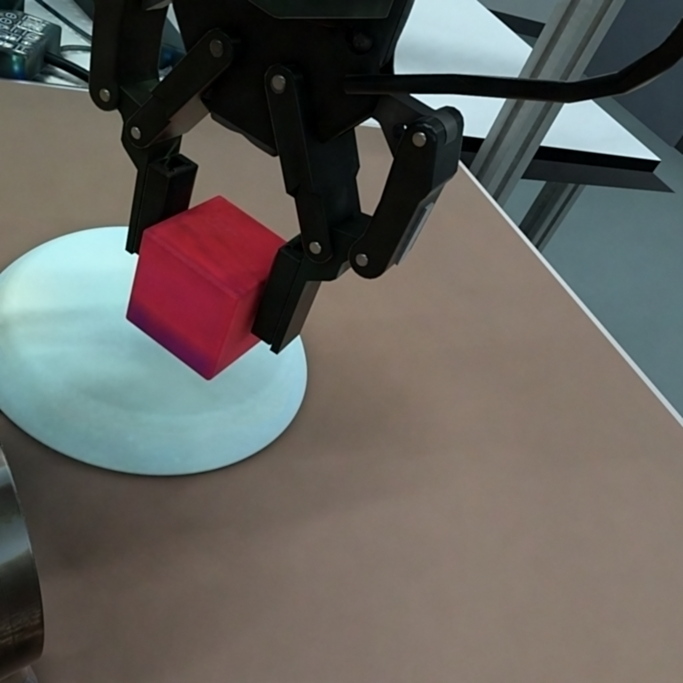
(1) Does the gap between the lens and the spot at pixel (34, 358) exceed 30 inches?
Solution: no
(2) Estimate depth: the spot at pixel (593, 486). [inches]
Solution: Seen from the camera, the spot at pixel (593, 486) lies at a depth of 17.4 inches.
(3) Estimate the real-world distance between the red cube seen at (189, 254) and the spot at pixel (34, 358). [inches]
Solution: Measured in 3D, the distance from the red cube seen at (189, 254) to the spot at pixel (34, 358) is 4.4 inches.
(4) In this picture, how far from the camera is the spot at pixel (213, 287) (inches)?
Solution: From the lens, the spot at pixel (213, 287) is about 10.8 inches away.
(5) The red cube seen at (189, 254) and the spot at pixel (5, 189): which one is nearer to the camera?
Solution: Between the red cube seen at (189, 254) and the spot at pixel (5, 189), the lens is nearest to the red cube seen at (189, 254).
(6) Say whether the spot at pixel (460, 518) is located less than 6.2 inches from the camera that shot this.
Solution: no
